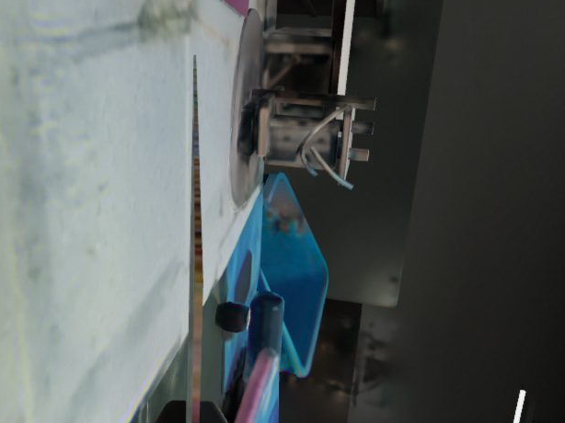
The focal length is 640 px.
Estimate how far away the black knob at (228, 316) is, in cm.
99.8
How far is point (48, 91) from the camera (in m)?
0.366
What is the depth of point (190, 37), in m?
0.634
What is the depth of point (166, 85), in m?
0.575
